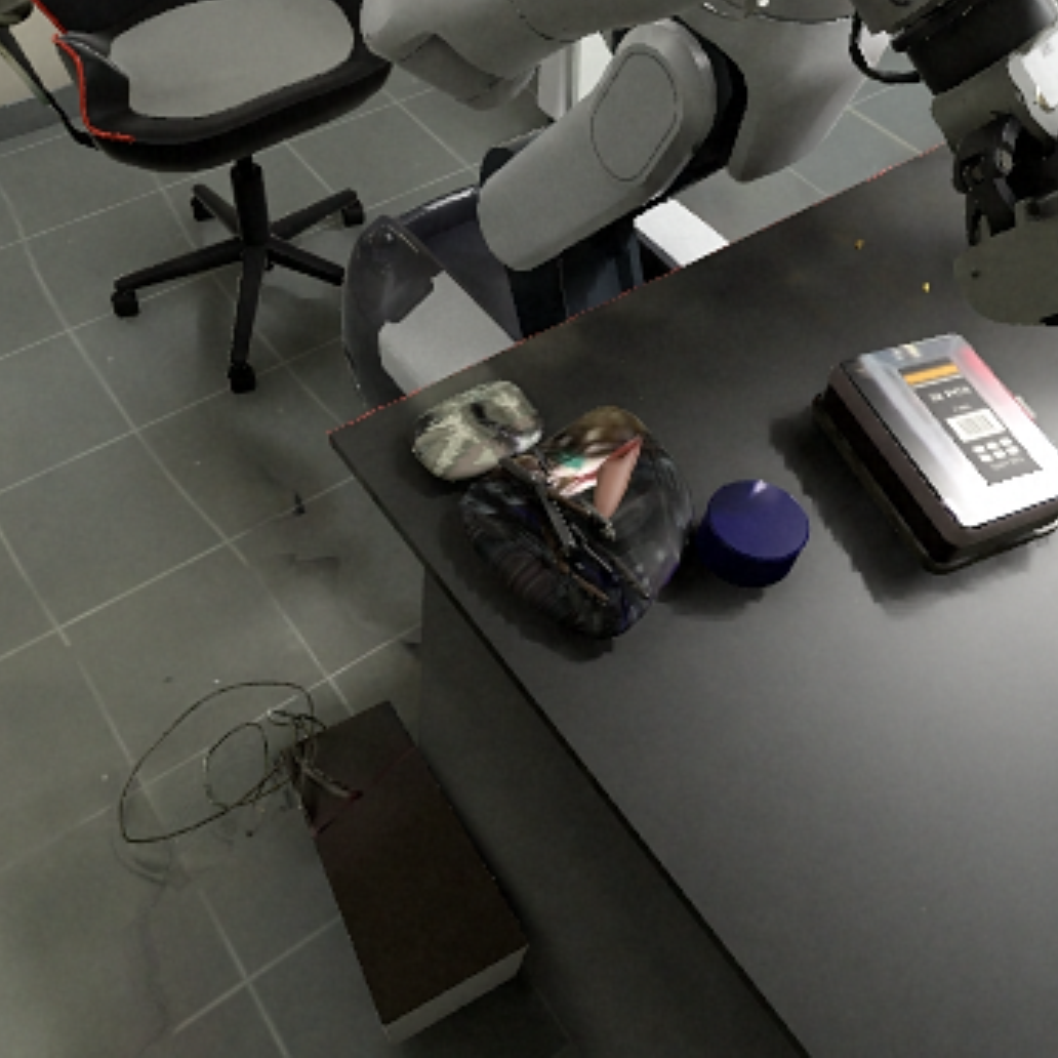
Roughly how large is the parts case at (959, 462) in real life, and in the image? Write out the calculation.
True size ≈ 17.0 cm
Endpoints: (880, 350), (1019, 547)
Size in the image = √((1019 - 880)² + (547 - 350)²) = 241 px
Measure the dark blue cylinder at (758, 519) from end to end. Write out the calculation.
True size ≈ 7.4 cm
Endpoints: (728, 580), (775, 485)
Size in the image = √((775 - 728)² + (580 - 485)²) = 106 px
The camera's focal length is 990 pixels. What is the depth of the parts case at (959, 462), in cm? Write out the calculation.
Distance = focal length · true size / size in the image = 990 · 17.0 / 241 = 69.8 cm
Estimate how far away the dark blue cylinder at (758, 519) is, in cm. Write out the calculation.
Distance = focal length · true size / size in the image = 990 · 7.4 / 106 = 69.1 cm
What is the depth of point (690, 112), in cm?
99.9
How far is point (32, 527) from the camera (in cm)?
166.0
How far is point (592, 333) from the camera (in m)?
0.826
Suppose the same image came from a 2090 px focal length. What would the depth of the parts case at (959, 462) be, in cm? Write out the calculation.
Distance = focal length · true size / size in the image = 2090 · 17.0 / 241 = 147.4 cm
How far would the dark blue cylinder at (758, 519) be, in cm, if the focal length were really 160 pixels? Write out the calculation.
Distance = focal length · true size / size in the image = 160 · 7.4 / 106 = 11.2 cm
